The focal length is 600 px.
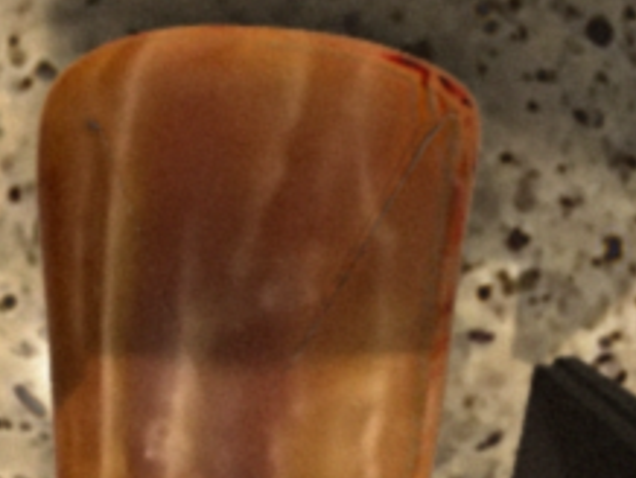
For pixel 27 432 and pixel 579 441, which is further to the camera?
pixel 27 432

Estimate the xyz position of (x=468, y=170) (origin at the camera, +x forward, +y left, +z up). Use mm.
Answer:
(80, -20, 9)

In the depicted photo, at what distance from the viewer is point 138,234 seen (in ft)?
0.232

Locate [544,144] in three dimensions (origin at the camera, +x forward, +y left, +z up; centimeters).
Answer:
(10.3, -4.1, 1.8)

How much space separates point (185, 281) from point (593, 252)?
3.04 inches

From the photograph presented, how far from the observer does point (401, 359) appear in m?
0.079

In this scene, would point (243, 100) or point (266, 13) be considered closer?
point (243, 100)

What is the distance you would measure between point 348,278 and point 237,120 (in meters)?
0.024

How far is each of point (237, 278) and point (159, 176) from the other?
0.62 inches

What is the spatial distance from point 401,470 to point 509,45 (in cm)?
7.4

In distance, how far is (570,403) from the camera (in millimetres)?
62

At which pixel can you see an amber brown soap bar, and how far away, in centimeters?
(217, 225), 7.2 centimeters

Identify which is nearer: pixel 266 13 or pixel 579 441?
pixel 579 441

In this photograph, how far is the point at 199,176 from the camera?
7.1 centimetres

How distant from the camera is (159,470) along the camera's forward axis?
7.5 cm

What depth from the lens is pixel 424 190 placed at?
76 millimetres

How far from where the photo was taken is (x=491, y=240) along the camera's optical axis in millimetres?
104

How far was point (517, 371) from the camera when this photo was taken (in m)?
0.108
